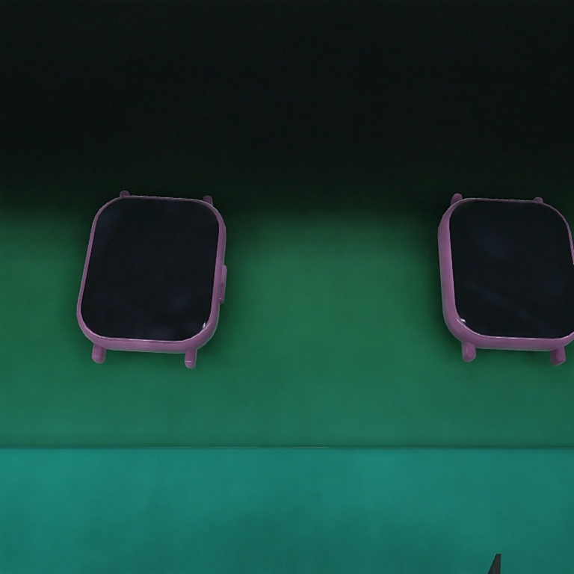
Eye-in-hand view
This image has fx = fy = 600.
is the gripper right of the spot at pixel [489, 205]
True or false?
Answer:
False
Give the along-axis distance from the fingertip plane to the watch near [502, 261].
Answer:
Roughly 9.1 cm.
Advance the TCP 6 cm along its approach direction: would it remain short of the spot at pixel [489, 205]? True or false?
Answer:
True
